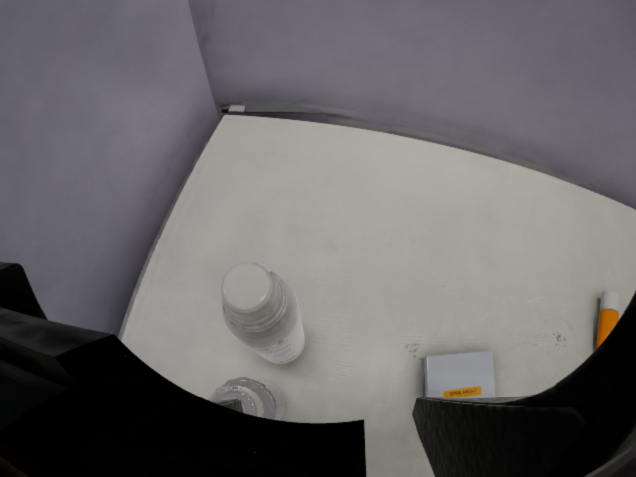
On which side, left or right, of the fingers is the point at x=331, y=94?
Right

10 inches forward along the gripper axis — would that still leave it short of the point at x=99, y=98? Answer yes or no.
No

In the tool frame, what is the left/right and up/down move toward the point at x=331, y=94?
1 inch right; 7 inches up

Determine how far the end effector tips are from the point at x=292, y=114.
Approximately 16 inches

